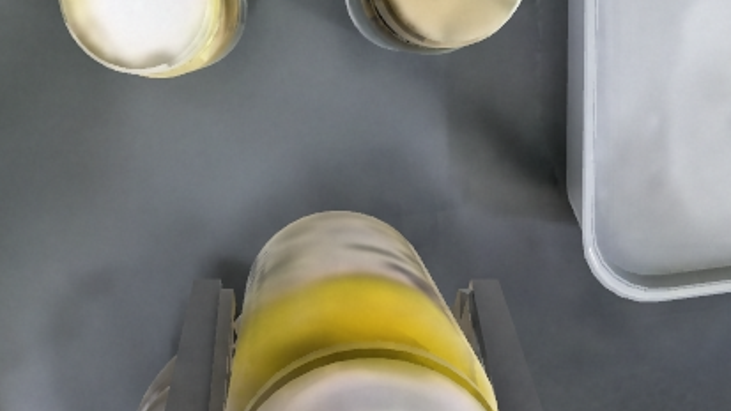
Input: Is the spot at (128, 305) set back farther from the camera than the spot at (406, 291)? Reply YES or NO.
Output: YES
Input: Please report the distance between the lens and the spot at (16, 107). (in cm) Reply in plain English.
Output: Judging by eye, the spot at (16, 107) is 22.7 centimeters from the camera.
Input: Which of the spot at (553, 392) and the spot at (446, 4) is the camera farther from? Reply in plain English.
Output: Comparing how far the spot at (553, 392) and the spot at (446, 4) are from the camera, the farther is the spot at (553, 392).
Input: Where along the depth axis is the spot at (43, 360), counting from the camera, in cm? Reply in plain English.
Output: From where the picture was taken, the spot at (43, 360) is about 24.5 centimeters away.
